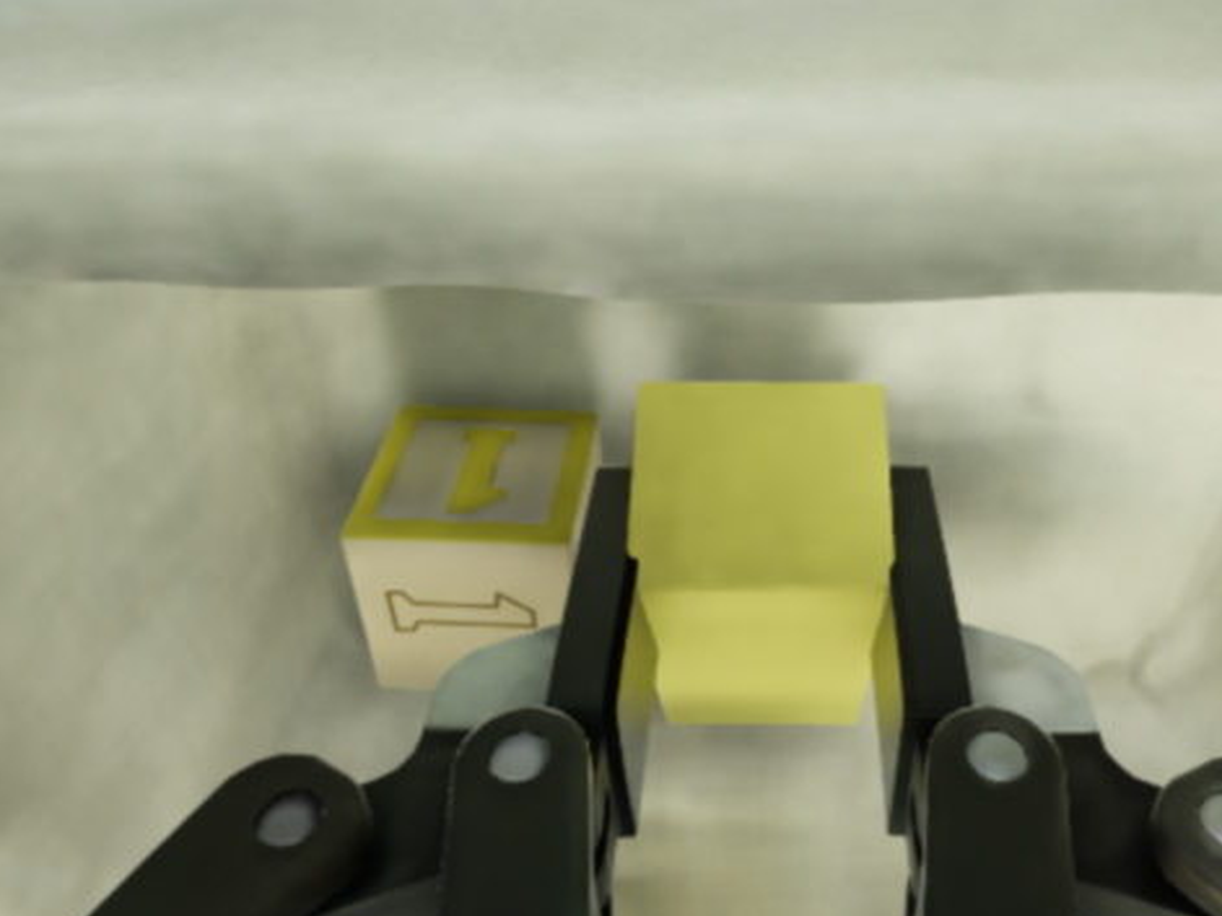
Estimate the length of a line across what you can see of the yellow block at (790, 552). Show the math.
True size ~ 2.9 cm
Edges: (627, 552), (895, 552)
Size in the image = 895 - 627 = 268 px
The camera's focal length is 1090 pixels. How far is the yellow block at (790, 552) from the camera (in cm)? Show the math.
Depth = focal length * true size / size in the image = 1090 * 2.9 / 268 = 11.8 cm
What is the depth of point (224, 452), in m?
0.143
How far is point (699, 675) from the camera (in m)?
0.144
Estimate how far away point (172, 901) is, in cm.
8.4
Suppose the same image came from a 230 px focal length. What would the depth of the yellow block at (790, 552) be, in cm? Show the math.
Depth = focal length * true size / size in the image = 230 * 2.9 / 268 = 2.5 cm
